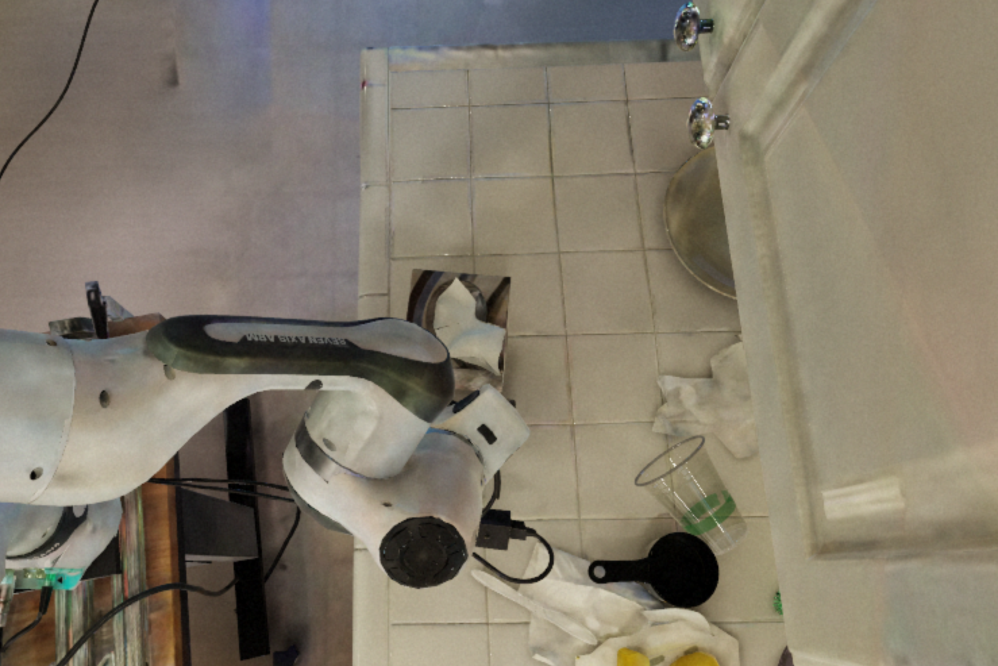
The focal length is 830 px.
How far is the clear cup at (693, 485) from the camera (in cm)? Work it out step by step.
True span ≈ 12.9 cm
Edge pixels: (661, 453), (745, 537)
Span in the image = √((745 − 661)² + (537 − 453)²) = 119 px
Depth = focal length × true span ÷ span in the image = 830 × 12.9 ÷ 119 = 90.0 cm
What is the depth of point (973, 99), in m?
0.295
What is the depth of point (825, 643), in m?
0.428
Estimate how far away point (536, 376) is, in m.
1.034
